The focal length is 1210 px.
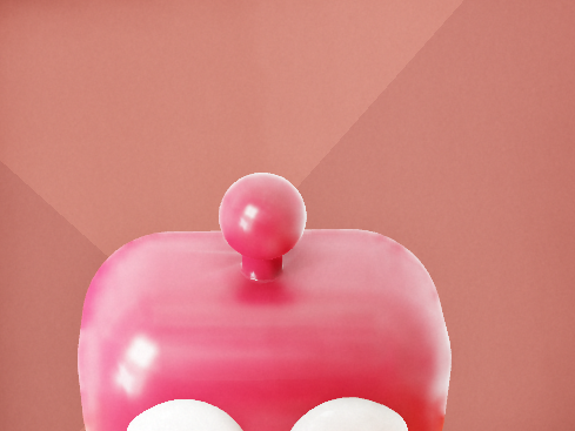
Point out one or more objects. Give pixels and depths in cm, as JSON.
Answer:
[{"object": "red minifigure", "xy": [194, 383], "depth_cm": 5.2}]

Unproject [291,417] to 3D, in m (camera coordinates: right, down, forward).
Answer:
(0.000, 0.009, 0.053)

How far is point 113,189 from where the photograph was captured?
14.8 centimetres

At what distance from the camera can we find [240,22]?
0.15 meters

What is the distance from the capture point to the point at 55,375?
5.78 inches

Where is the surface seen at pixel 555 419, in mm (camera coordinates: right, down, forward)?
(32, 24, 151)

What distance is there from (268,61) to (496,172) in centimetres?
3.1

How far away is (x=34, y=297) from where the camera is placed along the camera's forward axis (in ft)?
0.48

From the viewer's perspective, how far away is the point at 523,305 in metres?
0.15

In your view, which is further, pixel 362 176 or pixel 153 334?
pixel 362 176

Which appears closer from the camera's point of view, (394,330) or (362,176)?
(394,330)

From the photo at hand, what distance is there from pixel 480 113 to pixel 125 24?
45 mm

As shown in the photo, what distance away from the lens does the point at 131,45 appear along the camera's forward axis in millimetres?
149

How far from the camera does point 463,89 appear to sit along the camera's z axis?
0.15m

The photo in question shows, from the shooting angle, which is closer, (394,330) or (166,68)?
(394,330)

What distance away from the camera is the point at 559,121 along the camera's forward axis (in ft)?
0.50
